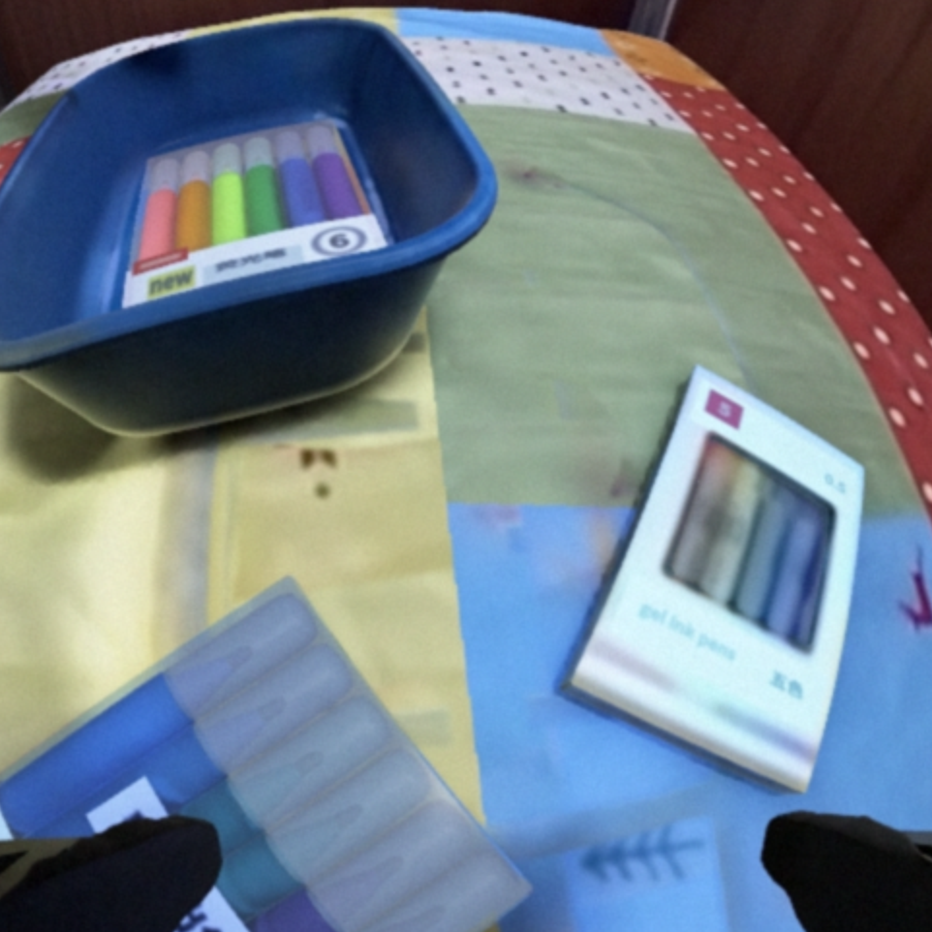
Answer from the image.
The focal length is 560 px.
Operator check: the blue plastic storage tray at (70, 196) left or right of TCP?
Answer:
left
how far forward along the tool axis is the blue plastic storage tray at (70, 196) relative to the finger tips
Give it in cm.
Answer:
10.4
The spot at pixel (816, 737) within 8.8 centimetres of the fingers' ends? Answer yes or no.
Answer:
no
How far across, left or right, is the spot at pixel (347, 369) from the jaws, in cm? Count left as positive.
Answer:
+3.7
